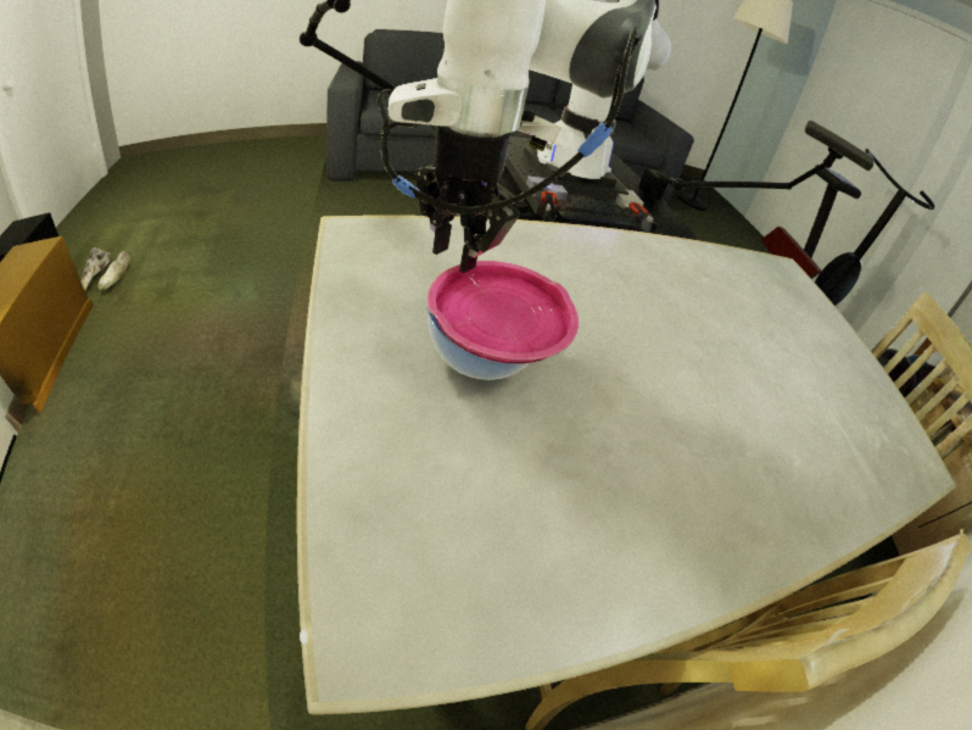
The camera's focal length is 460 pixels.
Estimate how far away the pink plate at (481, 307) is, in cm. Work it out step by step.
Real size: about 17.5 cm
Opposite edges: (427, 293), (577, 330)
Size in pixels = sqrt((577 - 427)^2 + (330 - 293)^2) = 154 px
Distance = focal length * real size / size in pixels = 460 * 17.5 / 154 = 52.3 cm
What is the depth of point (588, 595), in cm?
40.0
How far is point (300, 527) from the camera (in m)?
0.401
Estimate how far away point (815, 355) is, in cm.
74.3
